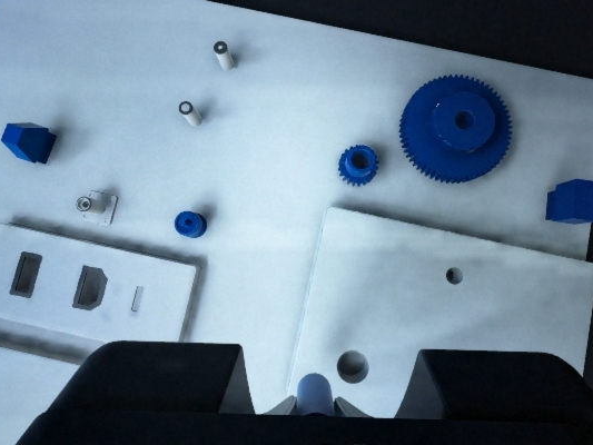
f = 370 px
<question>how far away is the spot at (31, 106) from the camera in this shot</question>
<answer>23.2cm.</answer>
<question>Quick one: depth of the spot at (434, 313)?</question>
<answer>19.7cm.</answer>
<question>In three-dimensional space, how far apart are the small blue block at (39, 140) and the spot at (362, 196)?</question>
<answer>18.6cm.</answer>
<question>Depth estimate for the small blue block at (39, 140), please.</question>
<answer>21.5cm.</answer>
